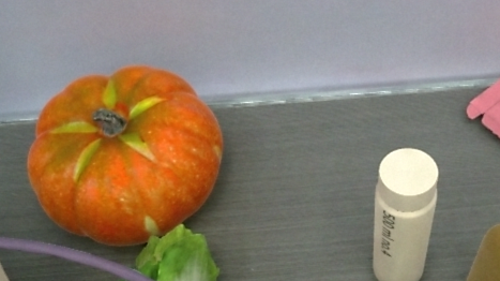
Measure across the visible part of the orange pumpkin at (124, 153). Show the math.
Actual span: about 22.2 cm
Edge pixels: (48, 215), (197, 95)
Span in the image = sqrt((197 - 48)^2 + (215 - 95)^2) = 191 px
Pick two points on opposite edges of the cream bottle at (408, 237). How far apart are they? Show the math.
Actual span: about 5.7 cm
Edge pixels: (373, 235), (429, 239)
Span in the image = sqrt((429 - 373)^2 + (239 - 235)^2) = 56 px
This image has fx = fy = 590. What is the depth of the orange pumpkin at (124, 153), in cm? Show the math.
Depth = focal length * actual span / span in the image = 590 * 22.2 / 191 = 68.6 cm
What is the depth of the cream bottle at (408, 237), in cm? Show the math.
Depth = focal length * actual span / span in the image = 590 * 5.7 / 56 = 60.1 cm
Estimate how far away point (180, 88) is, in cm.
72.8
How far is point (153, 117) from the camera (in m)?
0.680
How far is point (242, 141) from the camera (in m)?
0.827
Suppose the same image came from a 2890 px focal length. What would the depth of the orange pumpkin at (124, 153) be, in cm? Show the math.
Depth = focal length * actual span / span in the image = 2890 * 22.2 / 191 = 335.9 cm
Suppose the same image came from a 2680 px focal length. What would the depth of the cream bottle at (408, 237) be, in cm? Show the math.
Depth = focal length * actual span / span in the image = 2680 * 5.7 / 56 = 272.8 cm
